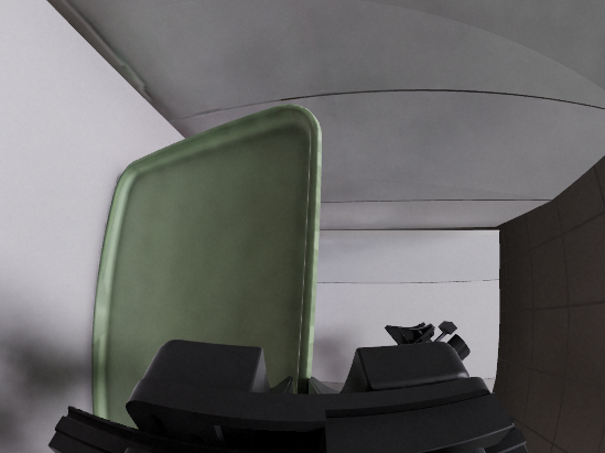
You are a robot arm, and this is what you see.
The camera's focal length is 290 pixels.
Query: What's the length of the vector from the spot at (20, 396) to the spot at (146, 254)? (in inches) Round it. Number only.
Result: 8
Query: does the spot at (352, 327) exceed 90 inches in distance from the camera
Result: no
Query: I want to know how far the spot at (136, 256) is from the spot at (352, 327). (in inches) Round it. Number only.
Result: 38
Query: From where the camera is, is the spot at (561, 115) the more distant one compared to the spot at (303, 155)?
Result: yes
Query: i need the depth for the spot at (146, 254)
(in inches) Round it. Number only.
Result: 10
Query: Seen from the camera, which is farther off, the spot at (136, 256) or the spot at (241, 178)?
Result: spot at (136, 256)
Query: Say the depth of the spot at (20, 396). (in inches) Round it. Number only.
Result: 6
